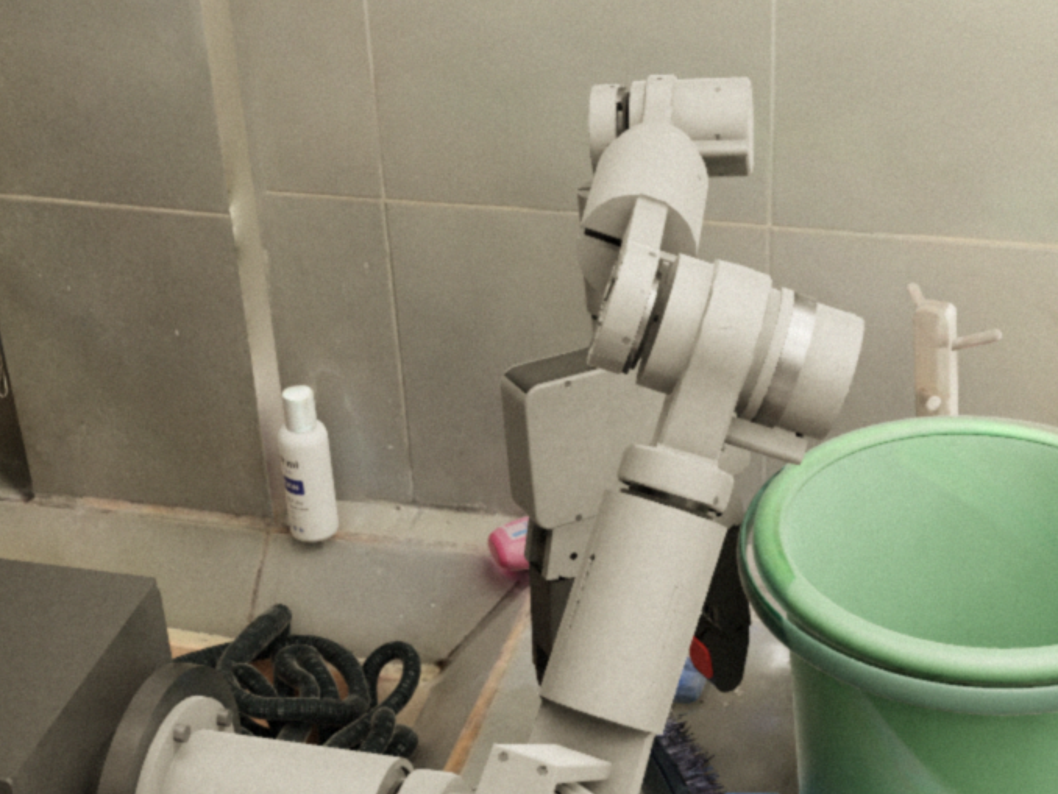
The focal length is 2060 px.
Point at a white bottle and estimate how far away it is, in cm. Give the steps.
Location: (319, 482)
Edge pixels: (284, 484), (332, 478)
Span in the image = √((332 − 284)² + (484 − 478)²) = 48 px
Physical span ≈ 4.5 cm
Depth = focal length × physical span / span in the image = 2060 × 4.5 / 48 = 193.1 cm
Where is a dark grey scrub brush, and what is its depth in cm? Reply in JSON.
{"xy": [684, 780], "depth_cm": 157.2}
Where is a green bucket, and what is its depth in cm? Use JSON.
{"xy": [983, 668], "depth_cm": 130.2}
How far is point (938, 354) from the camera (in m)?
1.64
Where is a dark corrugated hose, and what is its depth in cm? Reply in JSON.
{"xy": [342, 713], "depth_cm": 176.8}
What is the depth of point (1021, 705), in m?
1.30
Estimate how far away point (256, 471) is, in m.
1.96
